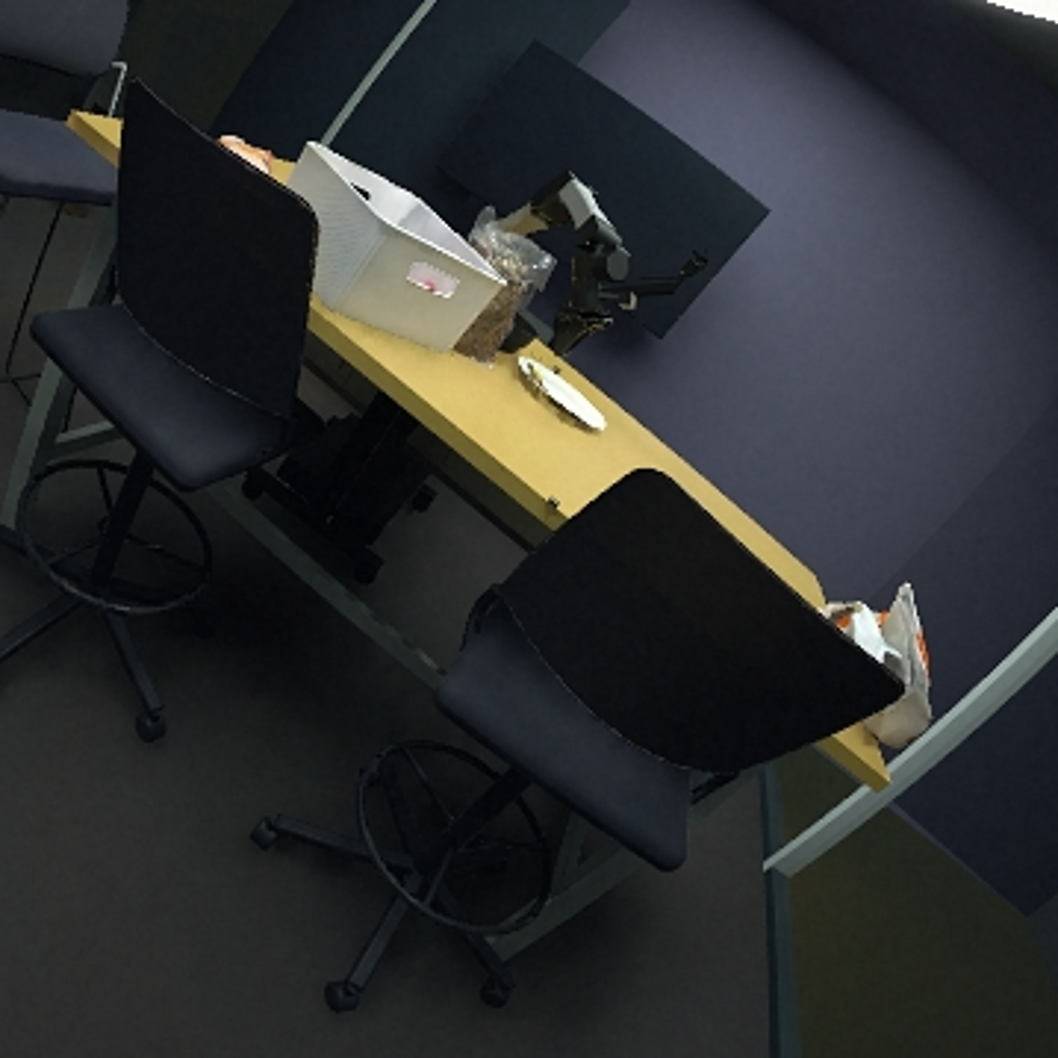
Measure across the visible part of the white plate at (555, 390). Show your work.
Physical span ≈ 21.6 cm
Edges: (519, 361), (600, 427)
Span in pixels = √((600 - 519)² + (427 - 361)²) = 104 px
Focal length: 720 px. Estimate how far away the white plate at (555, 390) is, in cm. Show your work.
Depth = focal length × physical span / span in pixels = 720 × 21.6 / 104 = 149.5 cm
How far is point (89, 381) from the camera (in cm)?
94.4
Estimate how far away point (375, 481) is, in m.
2.431
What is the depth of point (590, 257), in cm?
135.1
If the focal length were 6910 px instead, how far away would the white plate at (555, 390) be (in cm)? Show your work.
Depth = focal length × physical span / span in pixels = 6910 × 21.6 / 104 = 1435.2 cm
